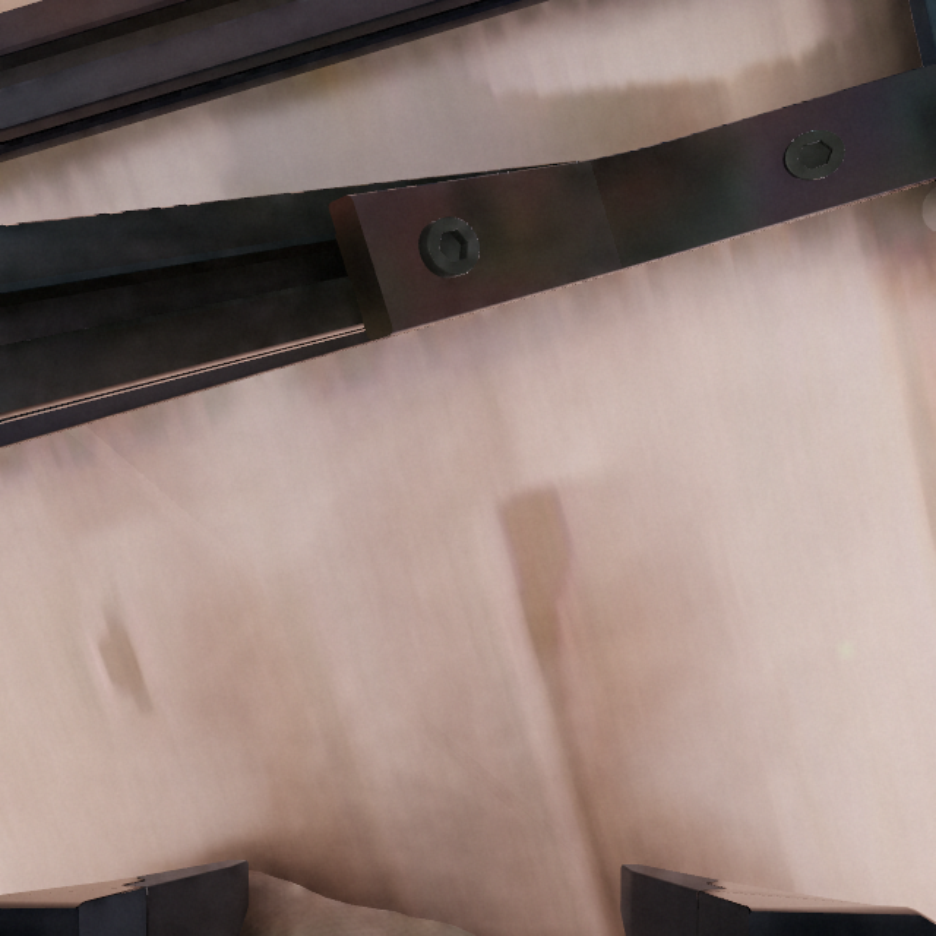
Give the lateral move that would center the gripper on pixel (89, 764).
=> 8.0cm left
Give the lateral move that would center the gripper on pixel (256, 691).
=> 4.1cm left
Give the lateral move that would center the gripper on pixel (404, 593).
=> 0.7cm left
How far forward is pixel (404, 593), measured from the fingertips along where the gripper points?
=> approximately 1.1cm
How far in front of the tool tip does pixel (256, 691) sit along the tool axis, ignoring sideways offset?
=> approximately 1.3cm
Looking at the wrist camera feed, what's the up/down separation between pixel (256, 691) and the gripper's pointing line?
=> 3.8cm up
In the wrist camera image, does the gripper need to move up or down to point straight at pixel (404, 593)?
=> up
How far ahead of your fingertips is pixel (89, 764), counting only the way the gripper faces?
=> approximately 1.4cm
